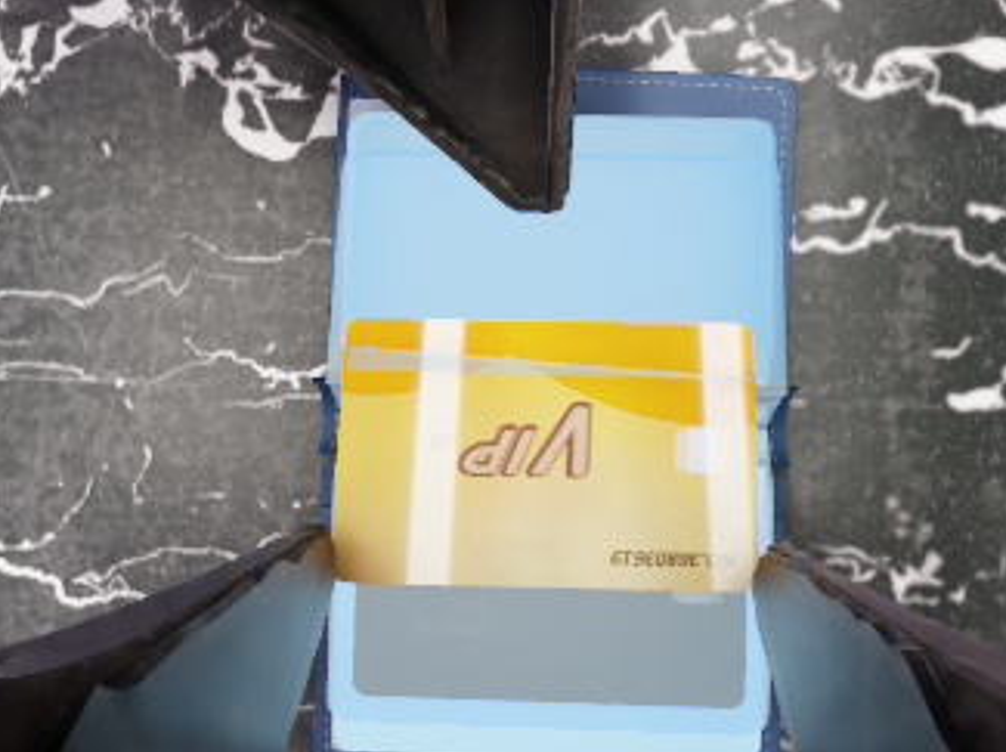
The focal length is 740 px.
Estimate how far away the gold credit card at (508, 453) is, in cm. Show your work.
True span ≈ 8.6 cm
Edges: (337, 451), (758, 457)
Apparent span = √((758 - 337)² + (457 - 451)²) = 421 px
Distance = focal length · true span / apparent span = 740 · 8.6 / 421 = 15.1 cm
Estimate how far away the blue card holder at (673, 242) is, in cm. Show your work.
True span ≈ 9.7 cm
Edges: (331, 279), (788, 316)
Apparent span = √((788 - 331)² + (316 - 279)²) = 458 px
Distance = focal length · true span / apparent span = 740 · 9.7 / 458 = 15.7 cm
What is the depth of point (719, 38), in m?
0.173
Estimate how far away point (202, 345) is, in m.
0.174
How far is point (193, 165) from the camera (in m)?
0.174
